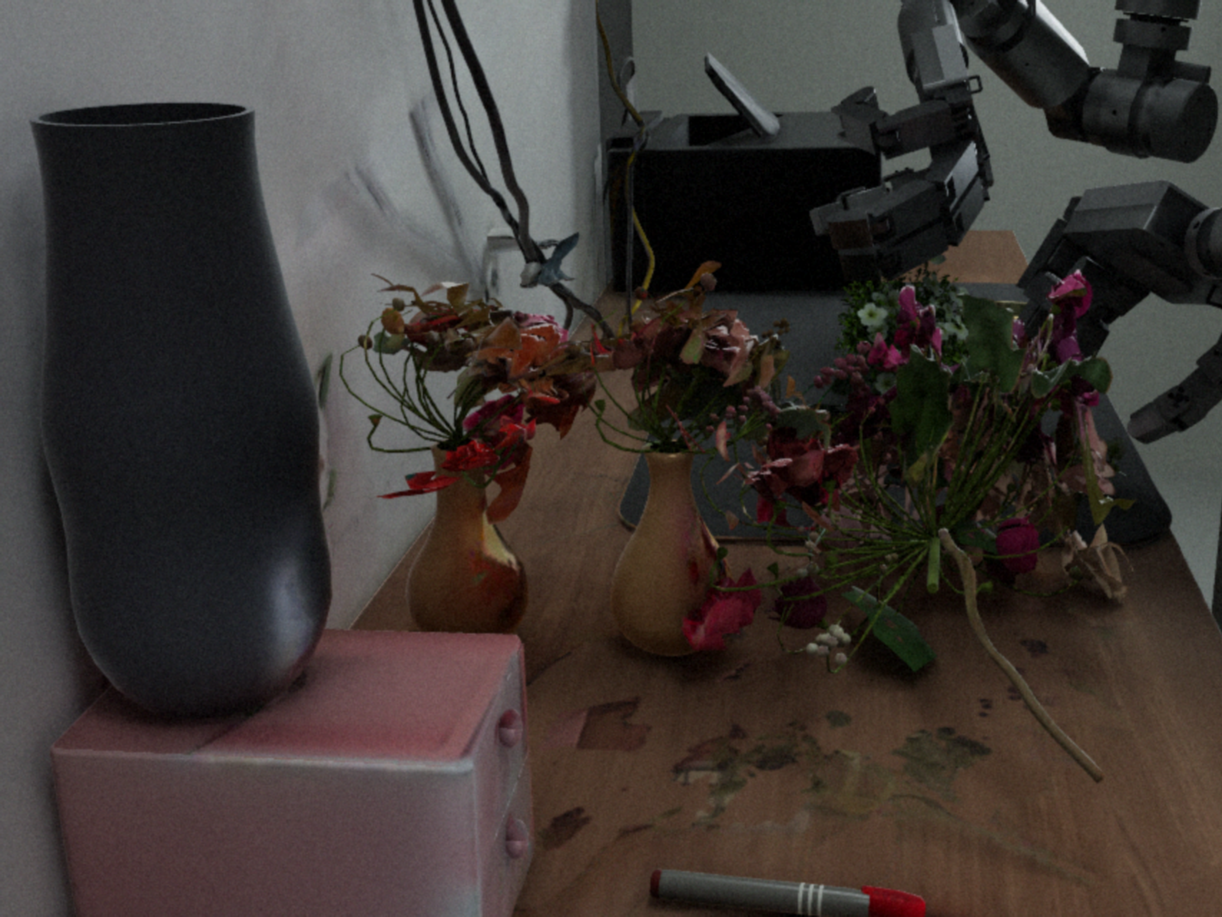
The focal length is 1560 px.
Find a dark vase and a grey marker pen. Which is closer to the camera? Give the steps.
Dark vase: at (154, 563), depth ≈ 54.7 cm
Grey marker pen: at (827, 907), depth ≈ 63.2 cm
Comparison: 54.7 < 63.2
Answer: dark vase
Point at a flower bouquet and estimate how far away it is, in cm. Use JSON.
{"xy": [669, 351], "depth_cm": 85.2}
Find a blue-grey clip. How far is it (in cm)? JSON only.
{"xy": [527, 277], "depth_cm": 119.0}
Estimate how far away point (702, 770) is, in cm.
75.1
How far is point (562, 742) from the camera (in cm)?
77.7
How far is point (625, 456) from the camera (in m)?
1.20
